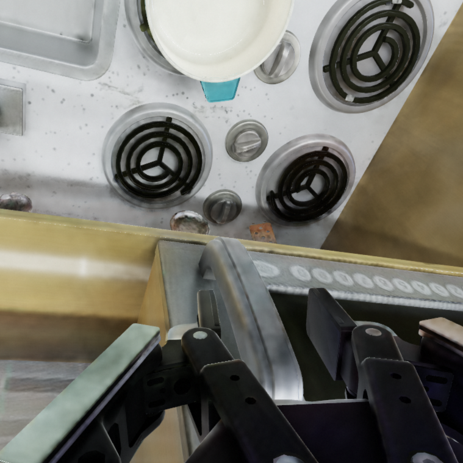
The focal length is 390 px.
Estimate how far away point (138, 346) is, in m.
0.113
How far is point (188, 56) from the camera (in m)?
0.392
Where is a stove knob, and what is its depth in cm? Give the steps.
Position in the image: (240, 143)
Edge pixels: (235, 154), (256, 133)
Span in the image = sqrt((256 - 235)^2 + (154 - 133)^2) = 30 px
True span: about 3.4 cm
Depth = focal length * true span / span in the image = 390 * 3.4 / 30 = 44.2 cm
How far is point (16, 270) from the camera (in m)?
0.254
